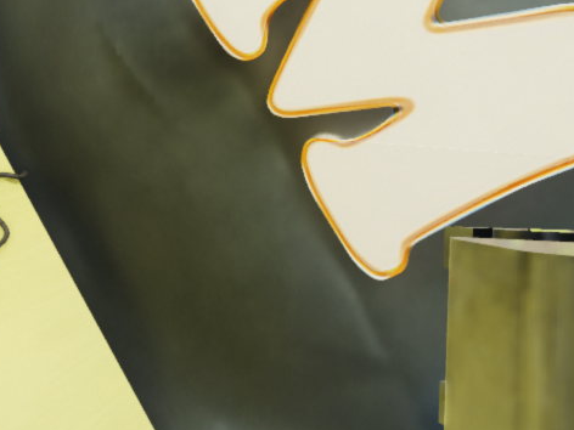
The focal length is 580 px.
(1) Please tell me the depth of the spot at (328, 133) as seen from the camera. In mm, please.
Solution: 551 millimetres
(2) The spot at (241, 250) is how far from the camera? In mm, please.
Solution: 641 millimetres
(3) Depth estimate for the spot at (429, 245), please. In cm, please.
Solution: 54.1 centimetres
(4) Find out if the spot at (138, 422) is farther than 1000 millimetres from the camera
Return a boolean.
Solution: False
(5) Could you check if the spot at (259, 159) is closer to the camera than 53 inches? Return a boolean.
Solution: True
